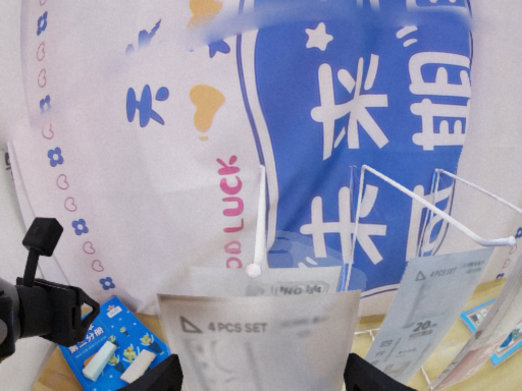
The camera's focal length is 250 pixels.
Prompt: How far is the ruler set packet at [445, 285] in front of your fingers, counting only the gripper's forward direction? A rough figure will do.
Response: 4 cm

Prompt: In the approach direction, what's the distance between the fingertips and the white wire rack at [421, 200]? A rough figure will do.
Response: 8 cm

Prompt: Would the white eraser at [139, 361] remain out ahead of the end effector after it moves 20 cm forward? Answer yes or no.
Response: no

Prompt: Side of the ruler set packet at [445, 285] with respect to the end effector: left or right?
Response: right

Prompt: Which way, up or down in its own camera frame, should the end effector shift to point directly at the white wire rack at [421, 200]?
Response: up

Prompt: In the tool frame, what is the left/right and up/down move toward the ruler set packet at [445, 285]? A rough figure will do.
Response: 12 cm to the right and 1 cm up

